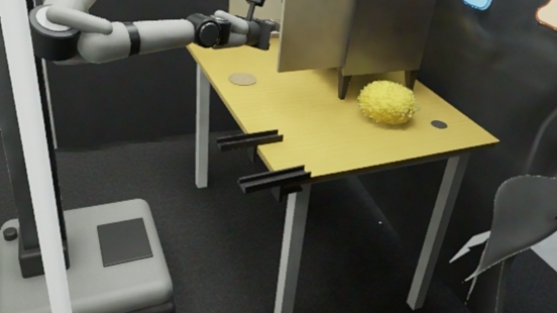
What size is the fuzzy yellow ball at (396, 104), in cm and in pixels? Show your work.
Physical span ≈ 17.8 cm
Edges: (359, 95), (418, 110)
Span in the image = √((418 - 359)² + (110 - 95)²) = 61 px
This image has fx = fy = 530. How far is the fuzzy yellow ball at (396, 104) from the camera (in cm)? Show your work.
Distance from the camera = focal length × physical span / span in the image = 530 × 17.8 / 61 = 154.7 cm
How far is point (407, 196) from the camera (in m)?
2.173
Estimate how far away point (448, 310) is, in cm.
193.6
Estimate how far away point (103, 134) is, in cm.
249.4
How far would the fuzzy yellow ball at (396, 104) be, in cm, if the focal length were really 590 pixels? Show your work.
Distance from the camera = focal length × physical span / span in the image = 590 × 17.8 / 61 = 172.2 cm
